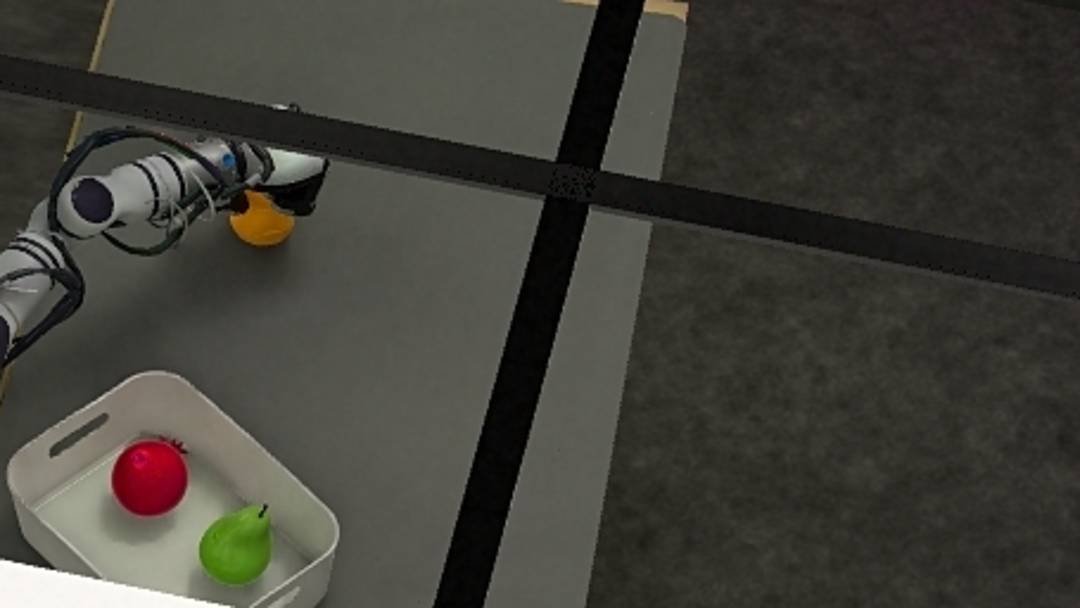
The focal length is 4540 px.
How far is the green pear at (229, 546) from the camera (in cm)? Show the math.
True size: about 7.3 cm
Opposite edges: (199, 550), (272, 542)
Size in pixels = sqrt((272 - 199)^2 + (550 - 542)^2) = 73 px
Depth = focal length * true size / size in pixels = 4540 * 7.3 / 73 = 454.0 cm
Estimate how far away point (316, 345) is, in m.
4.59
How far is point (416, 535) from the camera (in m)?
4.46
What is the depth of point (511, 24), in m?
4.85
